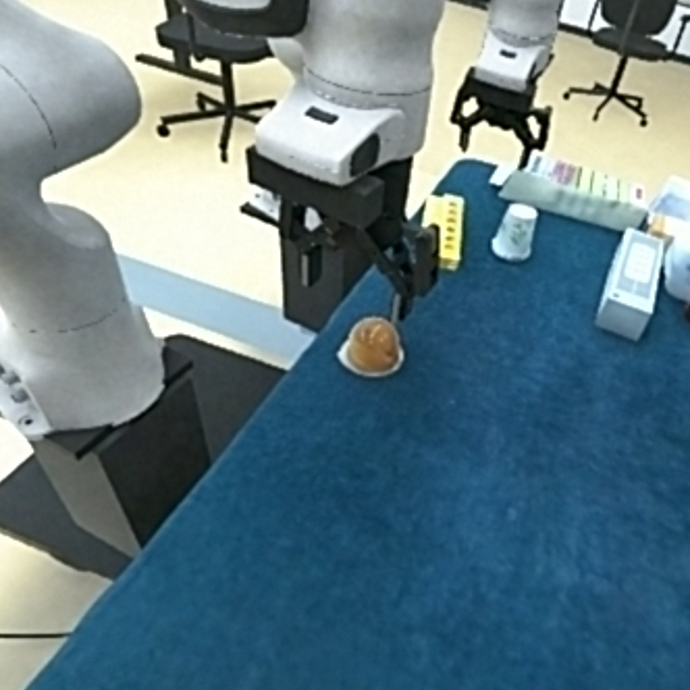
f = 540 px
Is the orange jelly cup at (360, 354) out past 40 cm from the camera? Answer yes or no. Answer: Yes
please estimate depth for the point at (472, 622)
Round it. Answer: The point at (472, 622) has a depth from the camera of 54 cm.
Report the depth value at the long box at (622, 292). Round it. Answer: From the lens, the long box at (622, 292) is about 82 cm away.
Depth reading at the point at (171, 597)? Round it. Answer: In this image, the depth of the point at (171, 597) is roughly 58 cm.
The point at (183, 464) — depth? Round it. Answer: Along the camera's viewing axis, the point at (183, 464) is 85 cm out.
What's the range from the camera to the point at (637, 591)? Round it. Answer: The point at (637, 591) has a depth from the camera of 55 cm.
The point at (620, 476) and the point at (152, 632): which of them is farther from the lens? Answer: From the camera's viewpoint, the farther of the point at (620, 476) and the point at (152, 632) is the point at (620, 476).
